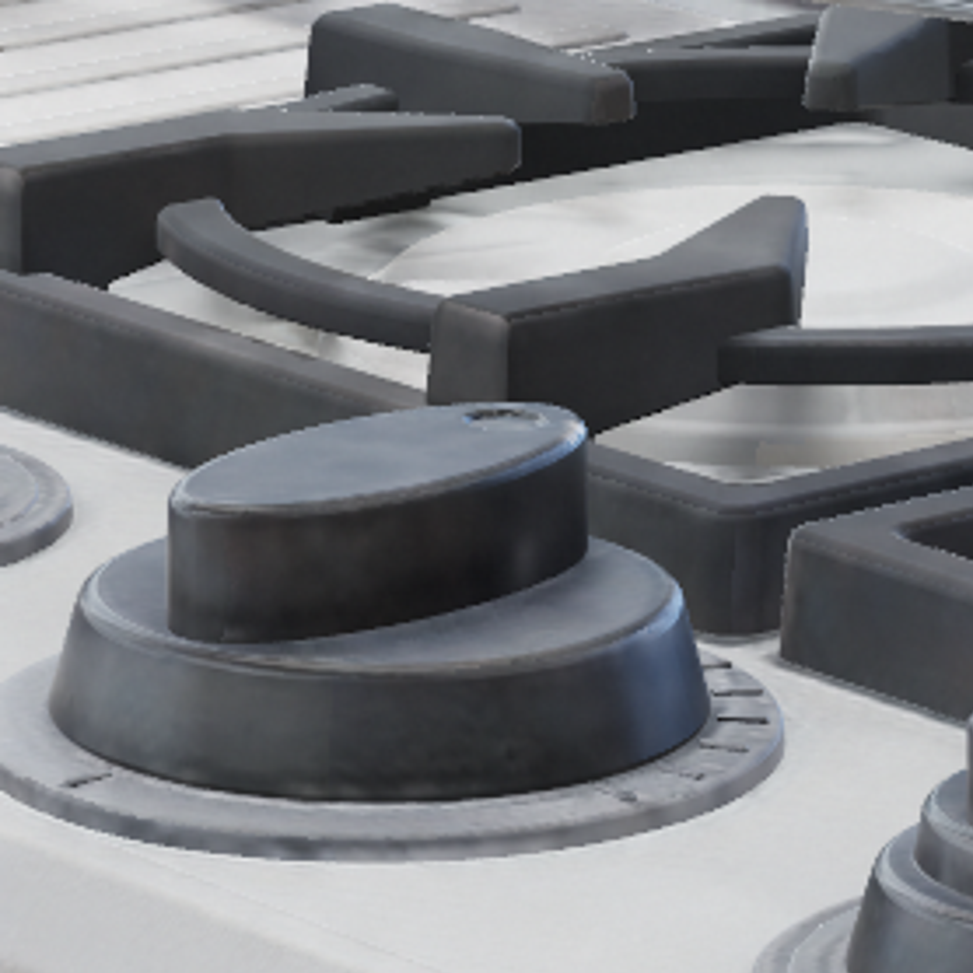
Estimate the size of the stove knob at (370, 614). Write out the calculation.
Physical size: about 4.5 cm
Edge pixels: (59, 653), (668, 577)
Apparent size = sqrt((668 - 59)^2 + (653 - 577)^2) = 614 px
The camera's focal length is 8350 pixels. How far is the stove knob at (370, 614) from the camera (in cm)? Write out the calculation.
Depth = focal length * physical size / apparent size = 8350 * 4.5 / 614 = 61.2 cm
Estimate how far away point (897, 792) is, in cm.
60.8
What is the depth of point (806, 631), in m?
0.637
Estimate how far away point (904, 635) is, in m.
0.629
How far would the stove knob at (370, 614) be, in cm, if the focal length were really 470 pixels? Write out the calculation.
Depth = focal length * physical size / apparent size = 470 * 4.5 / 614 = 3.4 cm
